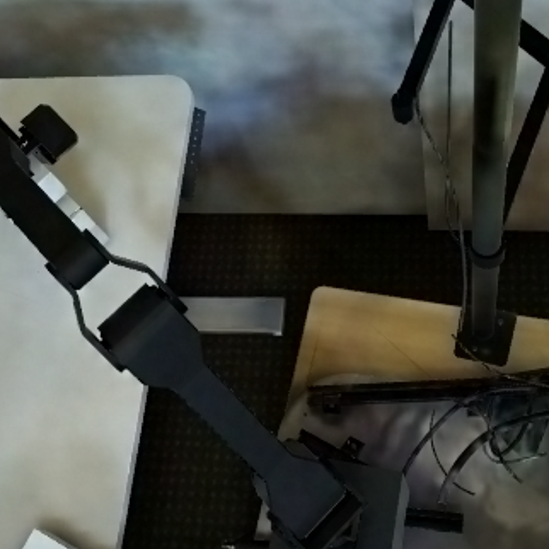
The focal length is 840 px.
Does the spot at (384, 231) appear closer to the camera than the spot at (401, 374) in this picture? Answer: no
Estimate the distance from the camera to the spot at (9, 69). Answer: roughly 166 cm
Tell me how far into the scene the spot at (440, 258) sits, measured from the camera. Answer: roughly 207 cm
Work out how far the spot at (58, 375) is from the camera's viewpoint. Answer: roughly 114 cm
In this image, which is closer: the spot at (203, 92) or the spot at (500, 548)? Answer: the spot at (500, 548)
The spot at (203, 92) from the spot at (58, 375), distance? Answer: roughly 75 cm
